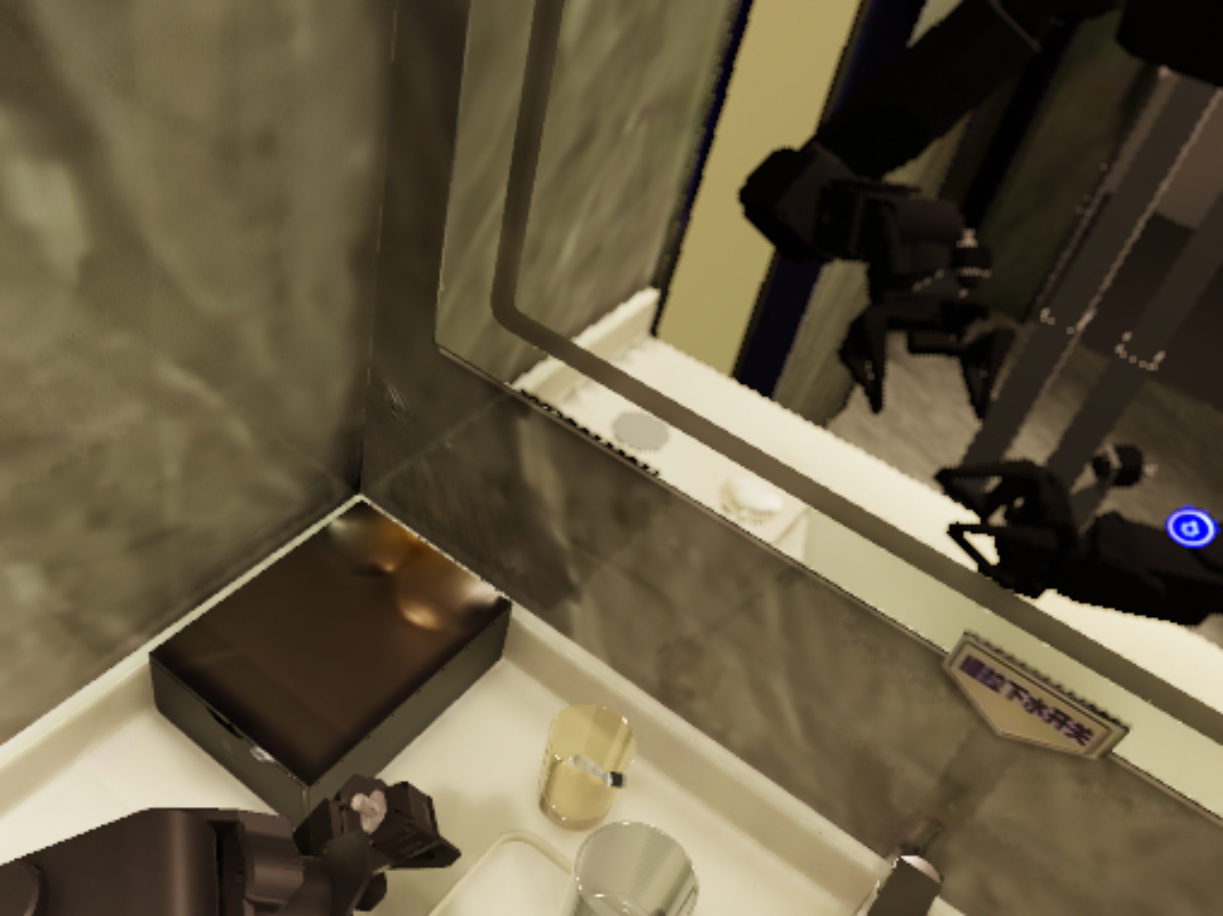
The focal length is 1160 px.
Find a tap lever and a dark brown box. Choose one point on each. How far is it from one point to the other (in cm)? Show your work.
Tap lever: pixel (890, 914), depth: about 74.3 cm
Dark brown box: pixel (409, 628), depth: about 97.7 cm
Gap in the image plane: about 36.2 cm
Depth gap = 97.7 - 74.3 = 23.4 cm
Total distance = sqrt(gap in the image plane^2 + depth gap^2) = sqrt(36.2^2 + 23.4^2) = 43.1 cm
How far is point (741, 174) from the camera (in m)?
0.653
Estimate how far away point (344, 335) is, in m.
0.943
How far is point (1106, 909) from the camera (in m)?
0.783
